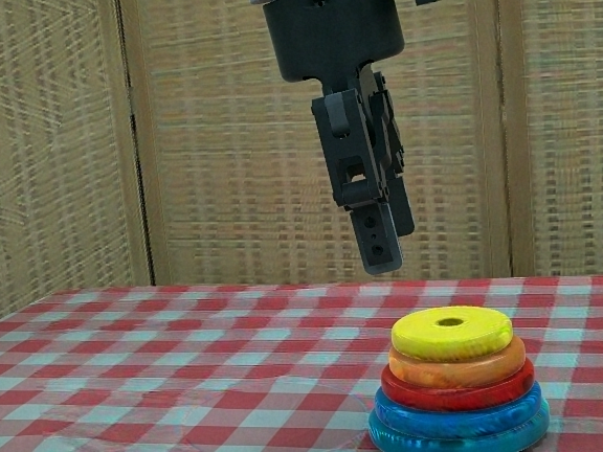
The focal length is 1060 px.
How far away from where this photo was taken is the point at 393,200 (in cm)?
67.9

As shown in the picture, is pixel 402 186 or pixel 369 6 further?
pixel 402 186

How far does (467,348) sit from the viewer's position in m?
0.65

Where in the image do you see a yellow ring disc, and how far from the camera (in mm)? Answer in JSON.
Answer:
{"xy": [429, 337], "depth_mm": 657}

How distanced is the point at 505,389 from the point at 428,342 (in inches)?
2.14

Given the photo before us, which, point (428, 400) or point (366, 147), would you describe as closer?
point (366, 147)

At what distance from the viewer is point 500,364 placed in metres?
0.65

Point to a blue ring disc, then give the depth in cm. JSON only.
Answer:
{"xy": [407, 422], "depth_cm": 65.1}

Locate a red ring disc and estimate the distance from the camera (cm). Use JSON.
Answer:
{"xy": [400, 397], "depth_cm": 66.1}

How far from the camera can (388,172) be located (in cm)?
67.7

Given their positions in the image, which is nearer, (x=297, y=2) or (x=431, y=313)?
(x=297, y=2)

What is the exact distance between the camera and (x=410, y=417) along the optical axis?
2.134 feet

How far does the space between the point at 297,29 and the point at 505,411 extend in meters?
0.26

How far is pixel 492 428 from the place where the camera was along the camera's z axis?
639mm

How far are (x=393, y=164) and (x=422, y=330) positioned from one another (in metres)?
0.11

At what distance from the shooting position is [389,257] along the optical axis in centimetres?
58.8

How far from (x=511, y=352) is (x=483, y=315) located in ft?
0.13

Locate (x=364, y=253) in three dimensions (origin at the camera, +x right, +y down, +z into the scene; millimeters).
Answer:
(36, 16, 597)

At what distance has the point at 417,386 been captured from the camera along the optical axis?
657mm

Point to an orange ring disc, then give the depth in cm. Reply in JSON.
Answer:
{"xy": [441, 376], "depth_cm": 64.4}

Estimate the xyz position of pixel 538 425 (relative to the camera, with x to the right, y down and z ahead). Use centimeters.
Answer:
(14.7, 12.4, 65.7)
